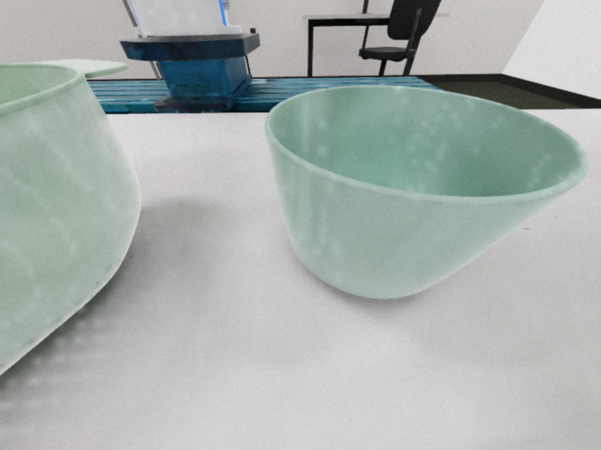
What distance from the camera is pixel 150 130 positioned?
0.30m

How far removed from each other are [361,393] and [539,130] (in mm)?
140

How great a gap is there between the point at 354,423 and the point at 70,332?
14.9 cm

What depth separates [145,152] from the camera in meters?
0.25

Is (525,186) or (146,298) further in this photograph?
(146,298)

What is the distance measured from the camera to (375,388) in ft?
0.28

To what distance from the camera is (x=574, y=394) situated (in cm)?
8.5

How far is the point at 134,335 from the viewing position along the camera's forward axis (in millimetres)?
103

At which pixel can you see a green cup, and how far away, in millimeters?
(401, 206), 53 millimeters

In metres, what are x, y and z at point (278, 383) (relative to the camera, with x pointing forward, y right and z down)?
(0.088, -0.010, 0.072)

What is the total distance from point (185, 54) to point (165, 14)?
0.05 metres

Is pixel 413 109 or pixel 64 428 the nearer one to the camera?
pixel 64 428

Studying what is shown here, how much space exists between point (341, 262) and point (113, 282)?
0.472 ft

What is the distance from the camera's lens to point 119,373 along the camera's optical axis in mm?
91

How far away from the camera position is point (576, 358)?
94mm

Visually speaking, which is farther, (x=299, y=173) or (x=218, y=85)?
(x=218, y=85)

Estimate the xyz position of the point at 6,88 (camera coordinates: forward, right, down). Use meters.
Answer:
(0.122, -0.185, -0.086)

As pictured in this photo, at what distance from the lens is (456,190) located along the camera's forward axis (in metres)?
0.13
